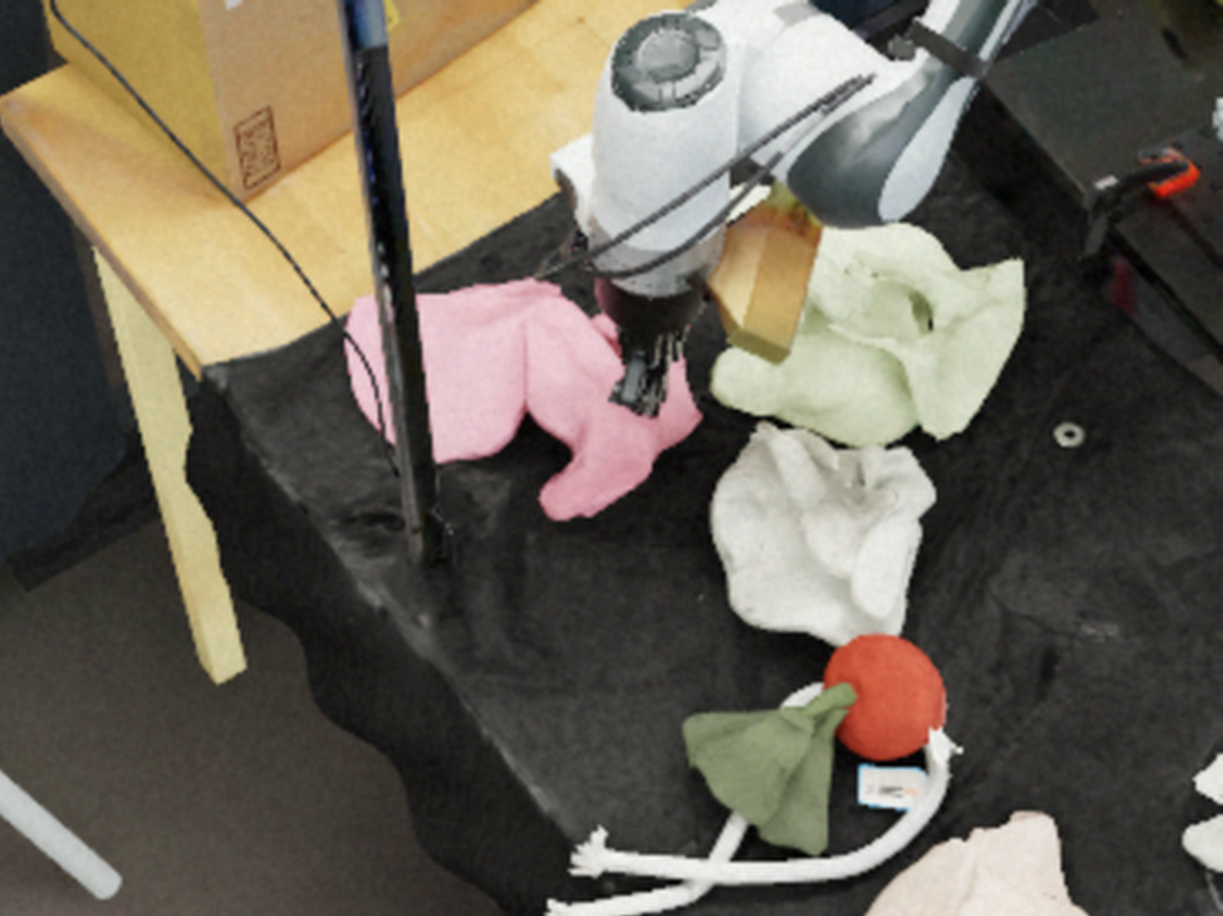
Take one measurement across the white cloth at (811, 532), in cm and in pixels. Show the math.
Physical size ≈ 14.8 cm
Opposite edges: (713, 507), (915, 559)
Size in the image = √((915 - 713)² + (559 - 507)²) = 209 px
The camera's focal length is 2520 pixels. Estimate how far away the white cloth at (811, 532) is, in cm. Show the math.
Distance from the camera = focal length · physical size / size in the image = 2520 · 14.8 / 209 = 178.4 cm
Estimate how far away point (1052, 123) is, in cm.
207.8
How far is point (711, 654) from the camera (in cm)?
177.4
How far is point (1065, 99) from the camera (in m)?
2.09
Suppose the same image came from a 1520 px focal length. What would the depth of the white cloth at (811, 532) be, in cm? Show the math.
Distance from the camera = focal length · physical size / size in the image = 1520 · 14.8 / 209 = 107.6 cm
